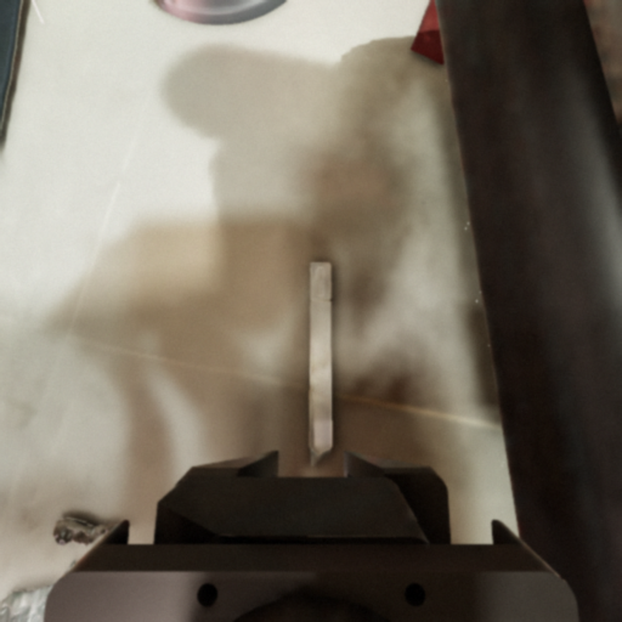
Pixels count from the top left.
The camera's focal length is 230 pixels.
(1) depth of the surface at (582, 385)
(in cm)
Solution: roughly 9.2 centimeters
(2) In three-dimensional space, how far apart are the silver utility knife seen at (318, 287) and the surface at (616, 249), in cm?
Solution: roughly 15.7 centimeters
(3) Estimate how far from the lens the silver utility knife seen at (318, 287) is. (in cm)
Solution: roughly 19.8 centimeters
(4) How far would I have to move to get from the surface at (559, 431) to the surface at (490, 17) in a straight line, in cm?
Solution: roughly 21.6 centimeters
(5) If you measured straight from the surface at (255, 465) to the surface at (510, 102) with a ruler, what would you get, in cm?
Solution: roughly 21.1 centimeters
(6) please estimate depth for the surface at (526, 339)
(in cm)
Solution: roughly 11.1 centimeters
(7) The surface at (582, 385) to the surface at (526, 339), how far, in cm?
Solution: roughly 2.6 centimeters
